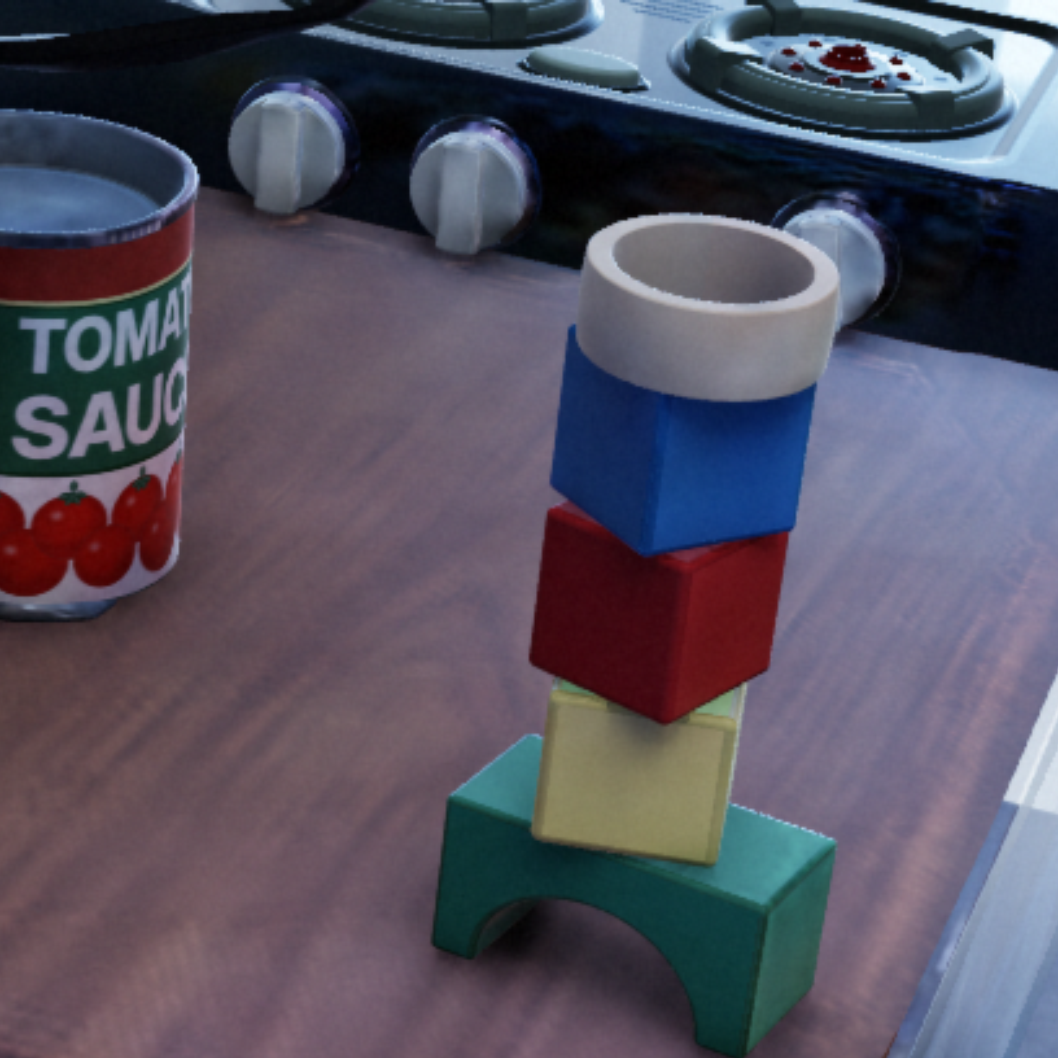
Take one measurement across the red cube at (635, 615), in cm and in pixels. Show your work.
Real span ≈ 4.1 cm
Endpoints: (536, 602), (775, 635)
Apparent span = sqrt((775 - 536)^2 + (635 - 602)^2) = 241 px
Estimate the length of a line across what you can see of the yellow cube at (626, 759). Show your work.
Real span ≈ 3.2 cm
Endpoints: (542, 747), (733, 776)
Apparent span = sqrt((733 - 542)^2 + (776 - 747)^2) = 193 px
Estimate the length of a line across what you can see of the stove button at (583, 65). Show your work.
Real span ≈ 2.9 cm
Endpoints: (529, 55), (640, 77)
Apparent span = sqrt((640 - 529)^2 + (77 - 55)^2) = 113 px
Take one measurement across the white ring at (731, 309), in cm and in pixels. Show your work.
Real span ≈ 4.0 cm
Endpoints: (578, 293), (834, 321)
Apparent span = sqrt((834 - 578)^2 + (321 - 293)^2) = 258 px
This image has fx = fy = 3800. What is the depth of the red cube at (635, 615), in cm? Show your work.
Distance from the camera = focal length * real span / apparent span = 3800 * 4.1 / 241 = 64.6 cm
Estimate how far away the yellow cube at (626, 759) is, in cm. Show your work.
Distance from the camera = focal length * real span / apparent span = 3800 * 3.2 / 193 = 63.0 cm
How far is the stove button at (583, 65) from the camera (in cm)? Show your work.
Distance from the camera = focal length * real span / apparent span = 3800 * 2.9 / 113 = 97.5 cm
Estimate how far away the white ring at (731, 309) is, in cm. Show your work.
Distance from the camera = focal length * real span / apparent span = 3800 * 4.0 / 258 = 58.9 cm
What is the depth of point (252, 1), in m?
0.982
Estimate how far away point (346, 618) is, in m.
0.770
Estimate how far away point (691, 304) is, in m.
0.580
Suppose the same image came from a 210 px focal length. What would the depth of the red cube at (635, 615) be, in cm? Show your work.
Distance from the camera = focal length * real span / apparent span = 210 * 4.1 / 241 = 3.6 cm
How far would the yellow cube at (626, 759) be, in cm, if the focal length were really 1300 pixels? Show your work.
Distance from the camera = focal length * real span / apparent span = 1300 * 3.2 / 193 = 21.6 cm
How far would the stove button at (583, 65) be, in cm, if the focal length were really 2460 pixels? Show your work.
Distance from the camera = focal length * real span / apparent span = 2460 * 2.9 / 113 = 63.1 cm
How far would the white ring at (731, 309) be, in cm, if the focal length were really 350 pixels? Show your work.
Distance from the camera = focal length * real span / apparent span = 350 * 4.0 / 258 = 5.4 cm
